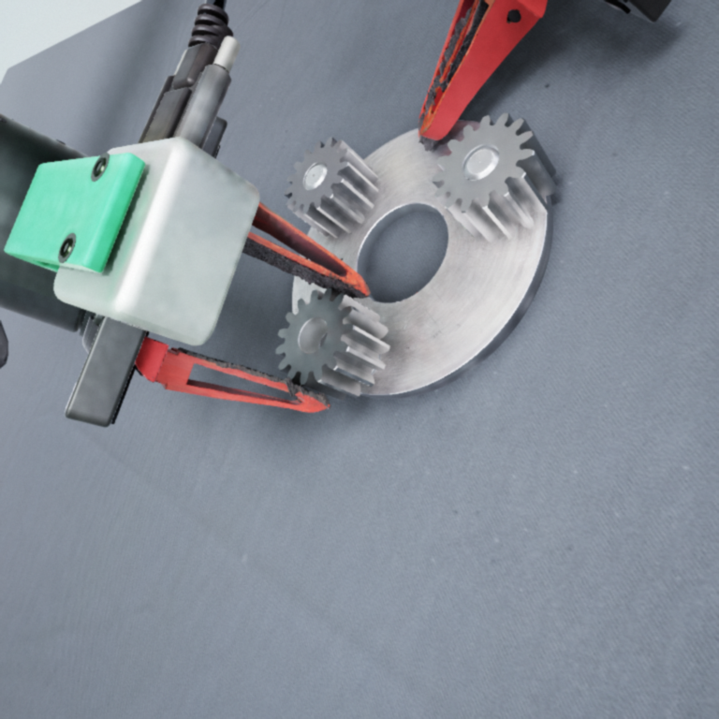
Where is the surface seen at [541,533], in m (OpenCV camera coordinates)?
(0.062, 0.060, 0.187)

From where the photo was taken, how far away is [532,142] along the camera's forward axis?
0.656 ft

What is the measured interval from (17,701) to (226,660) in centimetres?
20.1

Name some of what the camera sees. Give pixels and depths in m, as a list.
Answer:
- silver gear (346,336): 0.214 m

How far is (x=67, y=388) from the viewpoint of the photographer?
44.2 cm

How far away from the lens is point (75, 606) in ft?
1.13

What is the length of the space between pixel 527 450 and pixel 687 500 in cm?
5.2

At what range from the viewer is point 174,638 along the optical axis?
0.921 ft

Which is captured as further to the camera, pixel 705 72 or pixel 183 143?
pixel 705 72

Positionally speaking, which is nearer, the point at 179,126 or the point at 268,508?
the point at 179,126

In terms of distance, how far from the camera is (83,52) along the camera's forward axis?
0.70 meters

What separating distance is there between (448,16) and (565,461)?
24.6 centimetres

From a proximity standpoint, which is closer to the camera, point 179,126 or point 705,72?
point 179,126

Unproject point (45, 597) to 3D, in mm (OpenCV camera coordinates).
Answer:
(-212, 161, 368)

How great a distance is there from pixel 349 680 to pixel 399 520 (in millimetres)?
64

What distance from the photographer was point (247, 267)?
34.0 cm

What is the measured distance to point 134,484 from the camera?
0.34 meters

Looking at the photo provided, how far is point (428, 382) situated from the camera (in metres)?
0.22
